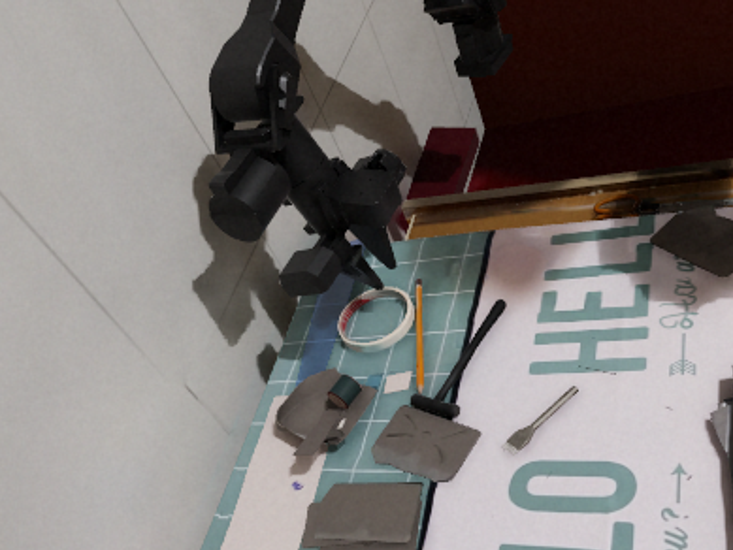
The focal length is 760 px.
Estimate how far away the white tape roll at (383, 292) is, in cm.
86.0
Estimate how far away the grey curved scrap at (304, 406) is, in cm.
83.5
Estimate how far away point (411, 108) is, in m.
1.367
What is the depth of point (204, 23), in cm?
85.1
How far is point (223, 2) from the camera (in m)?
0.882
